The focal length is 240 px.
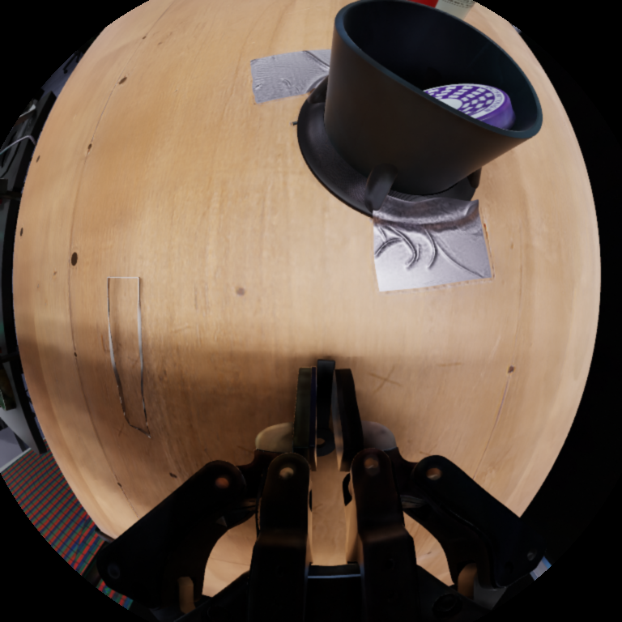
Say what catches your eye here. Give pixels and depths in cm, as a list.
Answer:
- black holder (390, 168): 7.7 cm

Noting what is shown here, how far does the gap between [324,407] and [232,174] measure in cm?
12.2

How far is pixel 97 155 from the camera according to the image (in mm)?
99

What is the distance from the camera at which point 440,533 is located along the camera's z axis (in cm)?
4.6

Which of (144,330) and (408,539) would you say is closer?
(408,539)

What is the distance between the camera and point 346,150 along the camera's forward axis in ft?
0.28

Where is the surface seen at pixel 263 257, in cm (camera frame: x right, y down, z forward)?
(-2.2, -2.5, 10.8)

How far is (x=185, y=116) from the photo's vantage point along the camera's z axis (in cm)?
9.8

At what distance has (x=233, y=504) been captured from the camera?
0.05 meters

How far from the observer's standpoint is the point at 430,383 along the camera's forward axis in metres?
0.12

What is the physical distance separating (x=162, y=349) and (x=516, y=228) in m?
0.22

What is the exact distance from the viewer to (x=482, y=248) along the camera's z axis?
10.7 cm

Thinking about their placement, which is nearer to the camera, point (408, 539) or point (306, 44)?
point (408, 539)

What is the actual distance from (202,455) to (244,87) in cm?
22.7

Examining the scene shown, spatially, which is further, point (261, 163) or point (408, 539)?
point (261, 163)

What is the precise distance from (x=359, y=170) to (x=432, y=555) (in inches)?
13.98

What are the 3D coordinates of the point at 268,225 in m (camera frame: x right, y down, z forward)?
(-0.020, -0.040, 0.107)

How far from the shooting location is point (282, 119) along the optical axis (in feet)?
0.33
